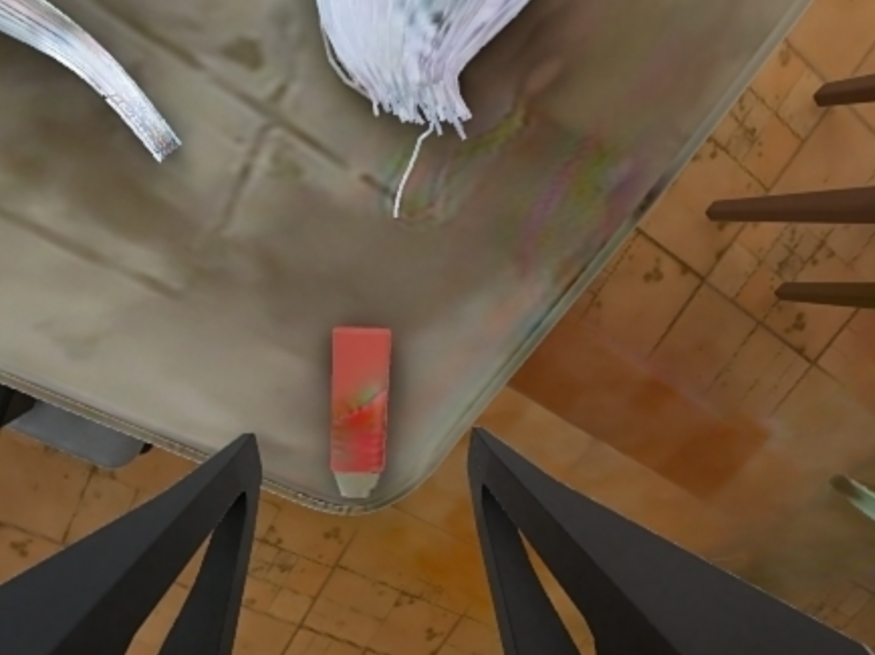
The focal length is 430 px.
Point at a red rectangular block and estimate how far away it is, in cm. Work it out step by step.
Position in the image: (363, 369)
Opposite edges: (332, 411), (386, 412)
Apparent span = √((386 − 332)² + (412 − 411)²) = 54 px
Physical span ≈ 2.4 cm
Distance from the camera = focal length × physical span ÷ apparent span = 430 × 2.4 ÷ 54 = 19.1 cm
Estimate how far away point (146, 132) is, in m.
0.154
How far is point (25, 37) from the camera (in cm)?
13.8
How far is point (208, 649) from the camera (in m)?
0.085
